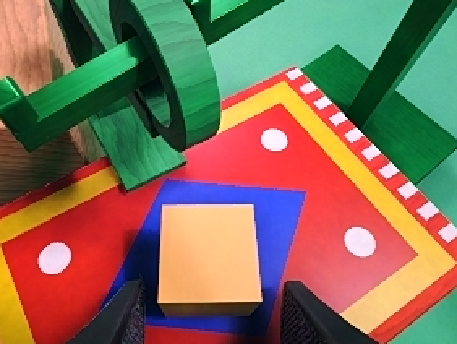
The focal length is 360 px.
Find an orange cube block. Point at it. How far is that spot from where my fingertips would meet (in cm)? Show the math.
Where the fingertips would meet: pixel (213, 308), depth ≈ 12.1 cm
Orange cube block: pixel (217, 237), depth ≈ 11.2 cm
Ahead = object depth − fingertip depth = 11.2 − 12.1 = -0.9 cm
Right of the fingertips ≈ 0.1 cm
Down from the fingertips ≈ -2.5 cm
Straight-line distance = √(ahead² + right² + down²) = √((-0.9)² + 0.1² + (-2.5)²) = 2.7 cm
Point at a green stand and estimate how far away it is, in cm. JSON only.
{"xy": [344, 80], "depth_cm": 25.9}
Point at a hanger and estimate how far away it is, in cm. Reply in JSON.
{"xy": [185, 114], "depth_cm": 6.3}
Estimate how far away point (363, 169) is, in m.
0.159
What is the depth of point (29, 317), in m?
0.128
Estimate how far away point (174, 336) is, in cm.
12.5
